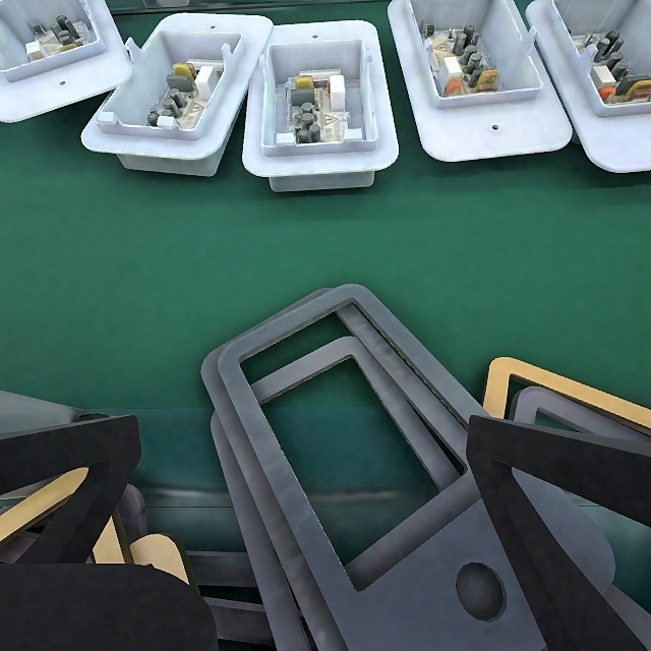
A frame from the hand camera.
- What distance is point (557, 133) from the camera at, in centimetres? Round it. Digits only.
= 23
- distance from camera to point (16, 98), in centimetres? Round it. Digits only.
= 25
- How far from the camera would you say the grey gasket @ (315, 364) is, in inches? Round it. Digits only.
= 8
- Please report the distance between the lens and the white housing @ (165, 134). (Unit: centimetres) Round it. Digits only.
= 23
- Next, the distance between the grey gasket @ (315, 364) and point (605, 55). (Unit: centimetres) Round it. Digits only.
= 35
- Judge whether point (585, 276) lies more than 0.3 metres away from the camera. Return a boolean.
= False
